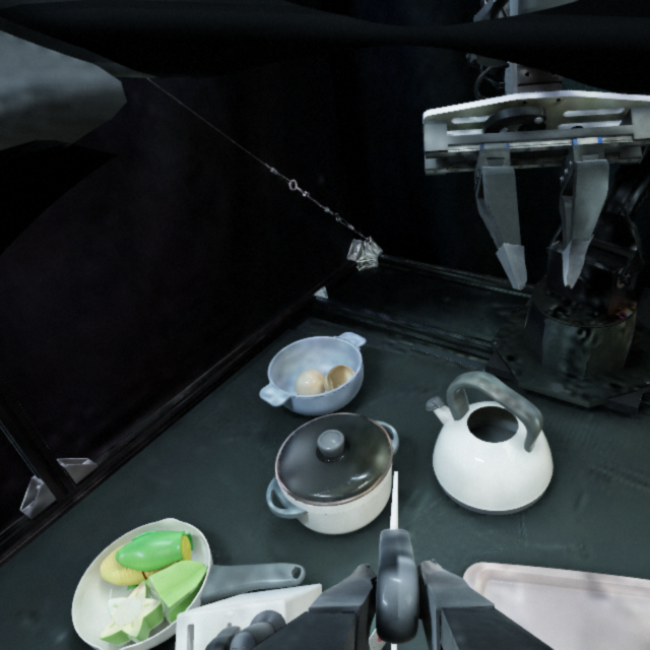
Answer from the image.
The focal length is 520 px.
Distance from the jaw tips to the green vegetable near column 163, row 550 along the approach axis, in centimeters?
29.0 cm
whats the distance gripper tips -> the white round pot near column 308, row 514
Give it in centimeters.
37.5 cm
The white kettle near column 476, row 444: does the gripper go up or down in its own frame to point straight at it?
down
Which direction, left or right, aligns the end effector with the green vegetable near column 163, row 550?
left
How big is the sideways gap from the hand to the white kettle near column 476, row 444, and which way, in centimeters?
right: 7.9 cm
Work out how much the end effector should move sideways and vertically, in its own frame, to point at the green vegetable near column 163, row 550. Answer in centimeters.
left: 21.2 cm, then down: 20.7 cm
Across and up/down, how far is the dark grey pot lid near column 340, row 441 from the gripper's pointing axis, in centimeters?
left: 5.4 cm, then down: 12.4 cm
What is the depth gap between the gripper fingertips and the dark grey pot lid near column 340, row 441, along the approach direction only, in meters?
0.343 m
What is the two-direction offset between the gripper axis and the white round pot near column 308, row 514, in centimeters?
left: 8.4 cm, then down: 18.6 cm
